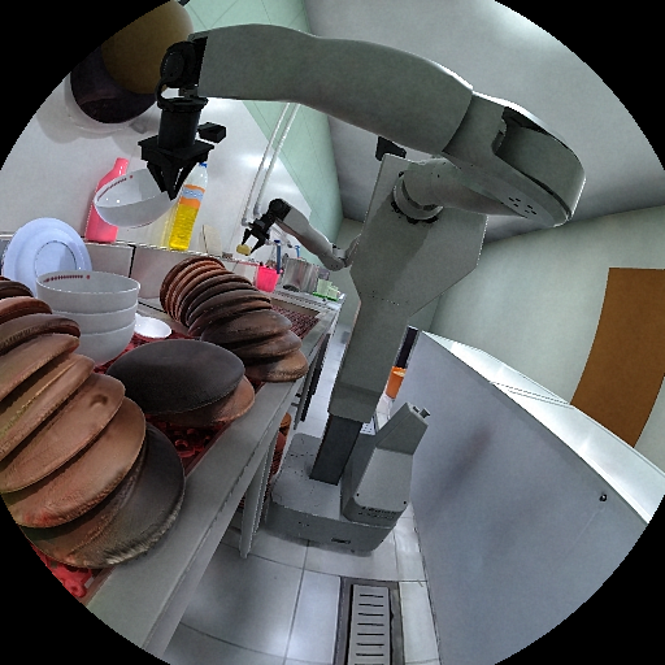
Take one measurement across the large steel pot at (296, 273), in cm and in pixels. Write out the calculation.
Real size ≈ 27.7 cm
Edge pixels: (284, 269), (316, 279)
Size in the image = √((316 − 284)² + (279 − 269)²) = 34 px
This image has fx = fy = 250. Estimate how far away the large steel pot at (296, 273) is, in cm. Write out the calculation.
Depth = focal length × real size ÷ size in the image = 250 × 27.7 ÷ 34 = 203.7 cm
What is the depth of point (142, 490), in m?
0.12
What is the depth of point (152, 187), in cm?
36.2
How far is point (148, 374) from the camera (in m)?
0.23
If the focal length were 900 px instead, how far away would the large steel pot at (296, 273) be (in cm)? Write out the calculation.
Depth = focal length × real size ÷ size in the image = 900 × 27.7 ÷ 34 = 733.2 cm
